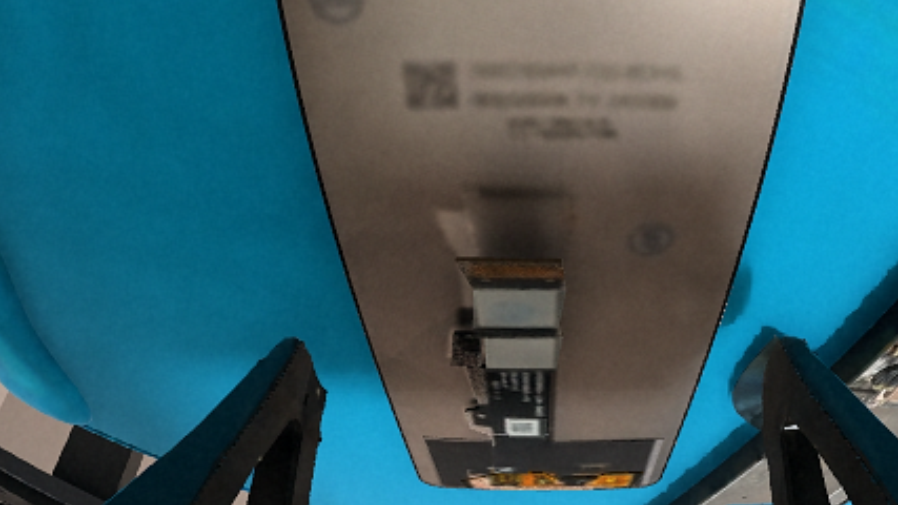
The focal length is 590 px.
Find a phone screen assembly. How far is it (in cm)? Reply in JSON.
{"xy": [482, 22], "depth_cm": 7.7}
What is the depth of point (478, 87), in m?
0.083
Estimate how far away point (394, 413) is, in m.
0.137
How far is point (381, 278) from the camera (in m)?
0.107
